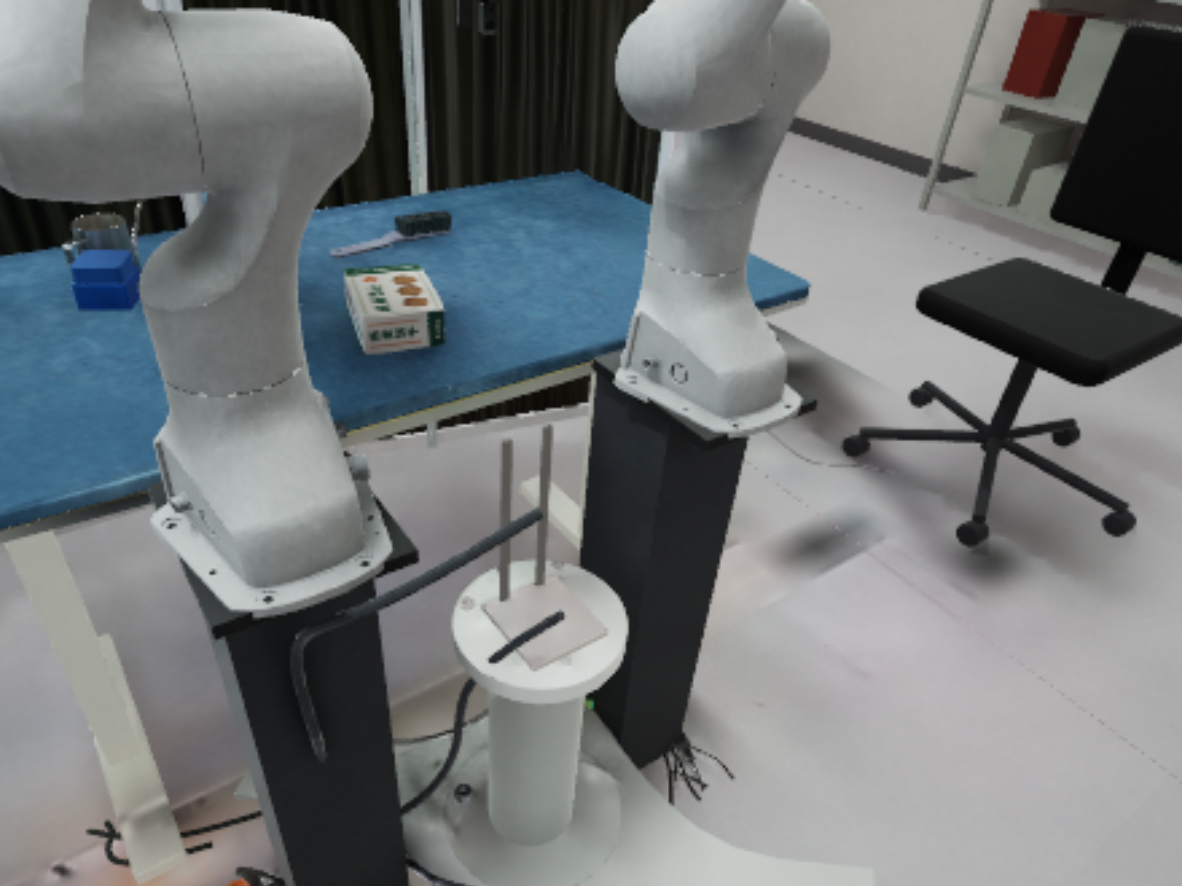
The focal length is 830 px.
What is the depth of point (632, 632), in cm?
113.9
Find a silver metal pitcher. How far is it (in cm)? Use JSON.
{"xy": [116, 234], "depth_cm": 107.0}
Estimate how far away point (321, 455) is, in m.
0.663
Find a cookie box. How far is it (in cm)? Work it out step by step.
Location: (398, 323)
Edges: (349, 313), (440, 300)
Size in the image = √((440 − 349)² + (313 − 300)²) = 92 px
Actual size ≈ 11.2 cm
Depth = focal length × actual size / size in the image = 830 × 11.2 / 92 = 101.0 cm
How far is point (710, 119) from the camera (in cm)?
74.9
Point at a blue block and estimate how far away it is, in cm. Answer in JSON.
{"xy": [114, 269], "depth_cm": 101.3}
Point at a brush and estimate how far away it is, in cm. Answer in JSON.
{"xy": [404, 224], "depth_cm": 125.1}
